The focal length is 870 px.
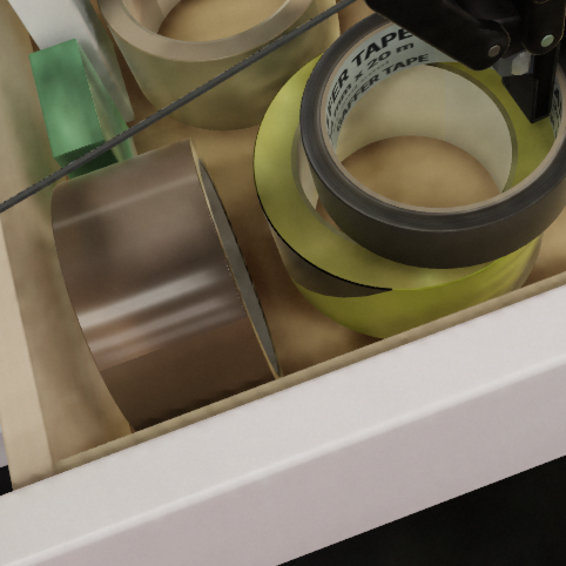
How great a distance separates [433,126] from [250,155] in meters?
0.079

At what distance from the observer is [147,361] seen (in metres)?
0.257

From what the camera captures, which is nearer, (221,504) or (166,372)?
(221,504)

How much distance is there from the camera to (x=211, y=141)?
0.381 m

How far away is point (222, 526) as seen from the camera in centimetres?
24.0

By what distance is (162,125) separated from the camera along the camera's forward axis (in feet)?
1.275

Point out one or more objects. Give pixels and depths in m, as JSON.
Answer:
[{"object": "dark grey tape", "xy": [438, 244], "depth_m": 0.262}, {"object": "packing tape", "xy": [156, 304], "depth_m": 0.253}]

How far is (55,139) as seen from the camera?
313 mm

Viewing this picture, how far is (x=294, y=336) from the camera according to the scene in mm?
338

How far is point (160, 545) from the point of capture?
235 millimetres

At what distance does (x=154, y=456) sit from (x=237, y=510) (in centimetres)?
3.0

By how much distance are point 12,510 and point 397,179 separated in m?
0.207

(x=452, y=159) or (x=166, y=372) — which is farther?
(x=452, y=159)

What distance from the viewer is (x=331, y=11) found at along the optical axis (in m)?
0.085

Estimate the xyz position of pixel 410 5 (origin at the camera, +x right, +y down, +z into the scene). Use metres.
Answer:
(0.031, -0.069, 0.213)

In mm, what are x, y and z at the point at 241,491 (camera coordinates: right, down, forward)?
(-10, 51, 212)

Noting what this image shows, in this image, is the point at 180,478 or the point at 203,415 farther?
the point at 203,415

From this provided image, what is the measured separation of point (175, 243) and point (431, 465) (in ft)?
0.332
